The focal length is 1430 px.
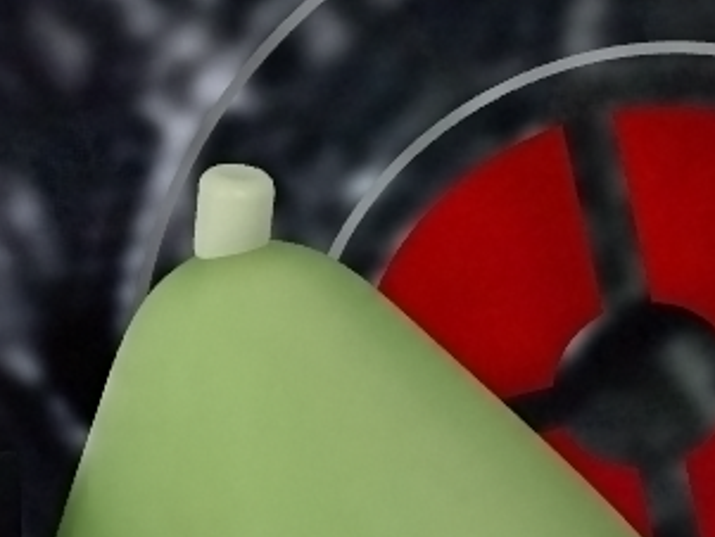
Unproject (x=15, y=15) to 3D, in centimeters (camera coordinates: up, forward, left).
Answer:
(2.0, 11.2, 2.7)

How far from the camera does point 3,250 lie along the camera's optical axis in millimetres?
119

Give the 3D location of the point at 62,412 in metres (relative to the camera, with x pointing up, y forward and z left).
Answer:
(-0.013, 0.125, 0.026)

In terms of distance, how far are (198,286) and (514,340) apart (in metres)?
0.068

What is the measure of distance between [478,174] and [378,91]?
0.43 inches

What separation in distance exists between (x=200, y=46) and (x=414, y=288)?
0.090ft

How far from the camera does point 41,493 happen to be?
0.128m

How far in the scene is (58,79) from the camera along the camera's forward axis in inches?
4.48

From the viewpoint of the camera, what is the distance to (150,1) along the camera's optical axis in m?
0.112

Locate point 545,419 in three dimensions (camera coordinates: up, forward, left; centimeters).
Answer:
(-1.3, 12.8, -1.6)

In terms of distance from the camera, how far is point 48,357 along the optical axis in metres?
0.123

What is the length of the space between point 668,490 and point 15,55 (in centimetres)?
6.9

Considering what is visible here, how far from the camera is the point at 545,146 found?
0.387 feet

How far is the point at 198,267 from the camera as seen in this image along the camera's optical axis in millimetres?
61

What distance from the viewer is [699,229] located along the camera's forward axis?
4.79 inches

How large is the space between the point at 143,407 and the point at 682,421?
0.080m

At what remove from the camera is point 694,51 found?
11.6 cm
